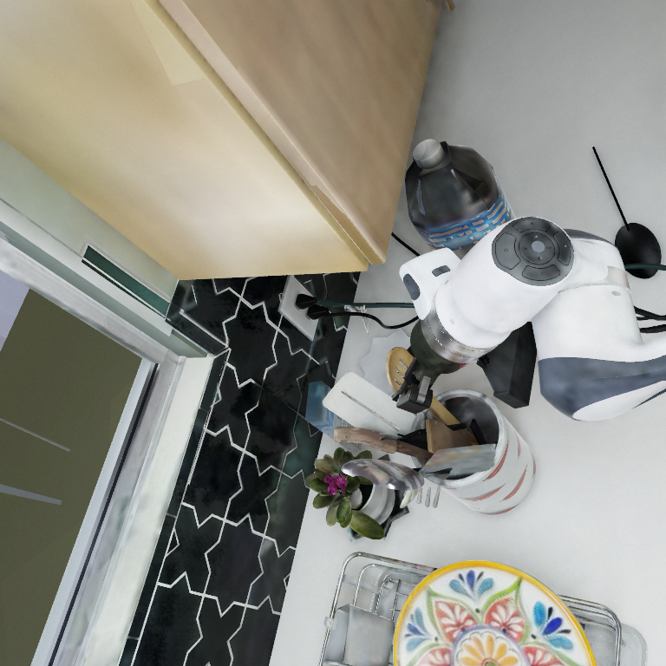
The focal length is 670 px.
**Question:** What's the camera's distance to the cooking utensil at <481, 461>?
**Answer:** approx. 32.9 inches

**Question:** Please tell me the depth of the black spoon at <643, 240> as seen from the camera.
**Answer:** approx. 43.4 inches

**Question:** Which object, point <545, 243> or point <138, 643>, has more distance to the camera?
**Answer:** point <138, 643>

